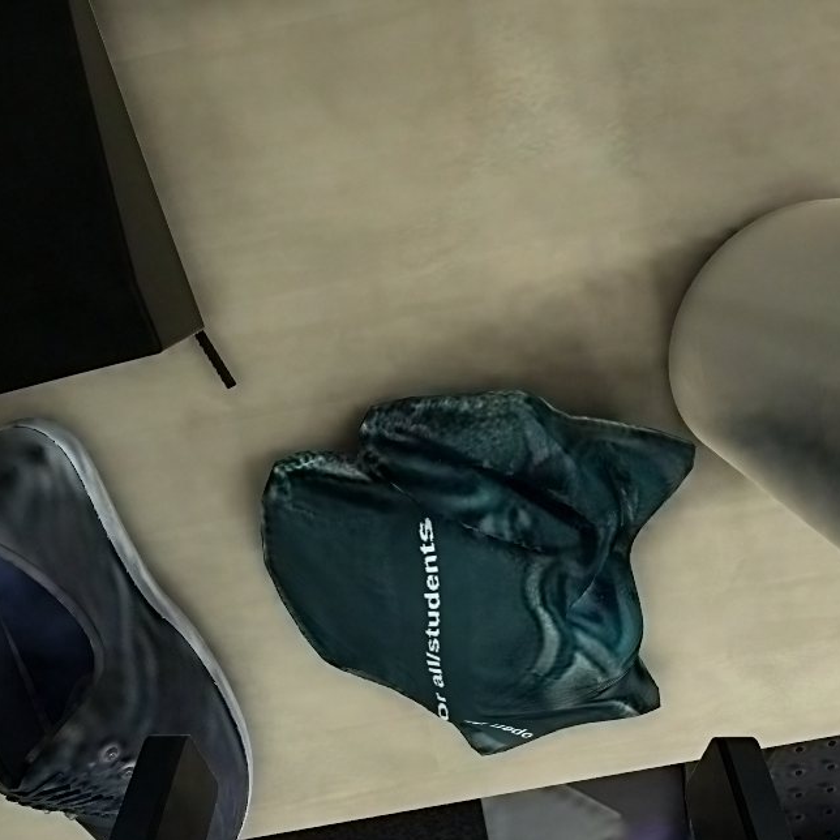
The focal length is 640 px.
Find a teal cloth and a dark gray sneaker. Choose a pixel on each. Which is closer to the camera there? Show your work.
Teal cloth: pixel (398, 544), depth ≈ 23.2 cm
Dark gray sneaker: pixel (18, 556), depth ≈ 20.8 cm
Compare the depths: 20.8 < 23.2
Answer: dark gray sneaker
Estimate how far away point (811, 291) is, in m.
0.175
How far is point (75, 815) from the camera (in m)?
0.275
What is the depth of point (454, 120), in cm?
22.3
